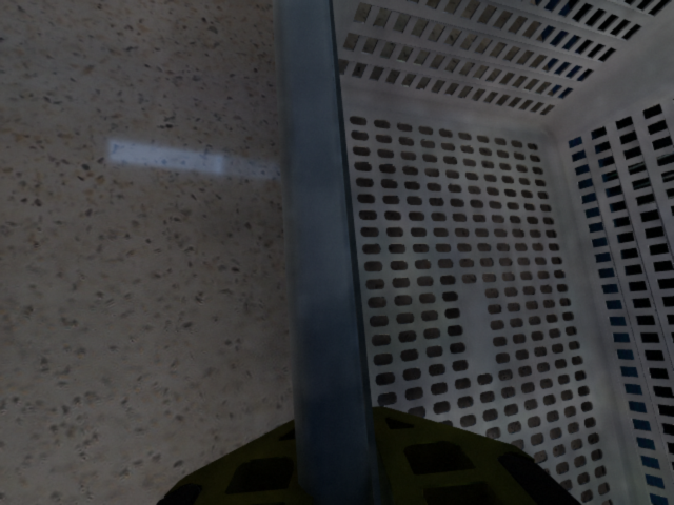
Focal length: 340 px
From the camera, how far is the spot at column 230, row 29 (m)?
0.202
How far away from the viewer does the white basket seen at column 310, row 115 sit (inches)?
2.7
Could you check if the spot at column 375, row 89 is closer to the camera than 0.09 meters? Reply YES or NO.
NO
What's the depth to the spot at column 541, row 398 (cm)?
20.5
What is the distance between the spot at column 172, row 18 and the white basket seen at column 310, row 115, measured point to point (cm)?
18.2
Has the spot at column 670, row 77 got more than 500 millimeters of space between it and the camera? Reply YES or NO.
NO
